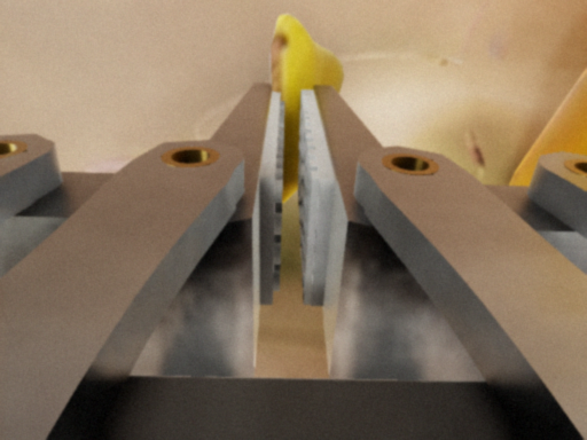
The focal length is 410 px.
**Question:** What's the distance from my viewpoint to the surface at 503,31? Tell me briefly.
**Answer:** 18.0 cm, roughly.

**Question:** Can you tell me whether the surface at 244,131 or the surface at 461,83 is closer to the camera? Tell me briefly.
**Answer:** Should be the surface at 244,131.

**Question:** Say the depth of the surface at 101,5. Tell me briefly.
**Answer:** About 9.6 cm from the camera.

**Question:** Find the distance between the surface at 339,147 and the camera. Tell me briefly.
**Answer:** Roughly 6.1 cm.

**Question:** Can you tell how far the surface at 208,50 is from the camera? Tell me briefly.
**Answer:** About 12.8 cm from the camera.

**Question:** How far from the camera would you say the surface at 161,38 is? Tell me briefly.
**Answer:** Maybe 11.4 cm.

